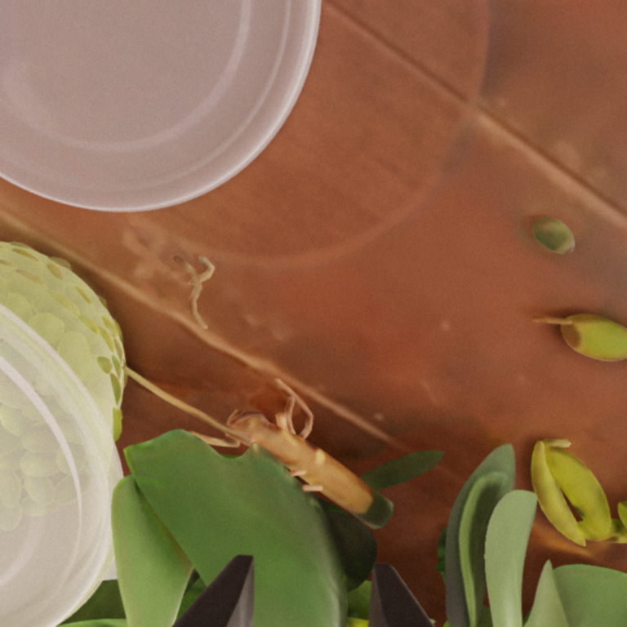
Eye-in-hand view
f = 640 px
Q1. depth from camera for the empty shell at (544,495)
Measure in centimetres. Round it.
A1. It's roughly 23 centimetres from the lens.

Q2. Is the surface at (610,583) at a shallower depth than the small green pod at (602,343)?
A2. No.

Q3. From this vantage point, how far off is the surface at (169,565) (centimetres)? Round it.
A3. Roughly 14 centimetres from the viewpoint.

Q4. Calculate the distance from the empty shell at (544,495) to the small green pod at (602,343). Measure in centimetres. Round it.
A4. About 6 centimetres apart.

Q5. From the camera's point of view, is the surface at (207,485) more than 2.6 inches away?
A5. Yes.

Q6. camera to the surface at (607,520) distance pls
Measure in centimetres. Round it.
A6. Approximately 23 centimetres.

